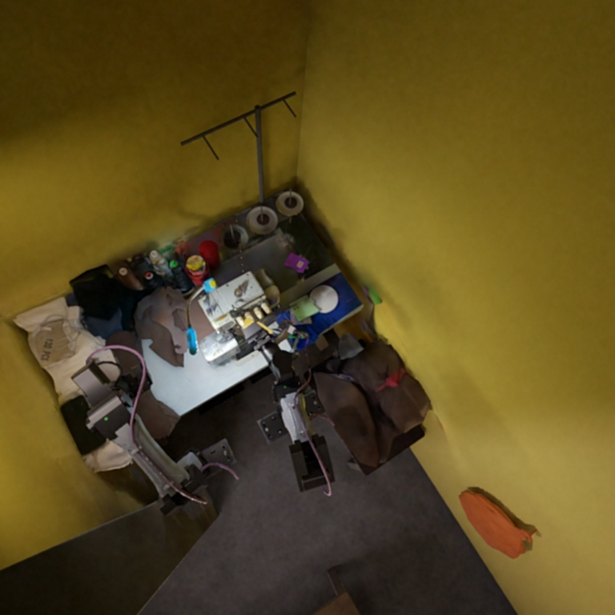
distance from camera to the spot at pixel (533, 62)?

about 0.62 meters

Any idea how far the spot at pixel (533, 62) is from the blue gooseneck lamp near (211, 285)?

about 1.00 meters

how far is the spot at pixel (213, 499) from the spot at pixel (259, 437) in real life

about 0.33 meters

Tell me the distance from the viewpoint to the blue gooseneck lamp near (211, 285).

about 1.38 meters

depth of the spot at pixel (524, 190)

about 0.75 meters

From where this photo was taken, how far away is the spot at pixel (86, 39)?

about 0.82 meters

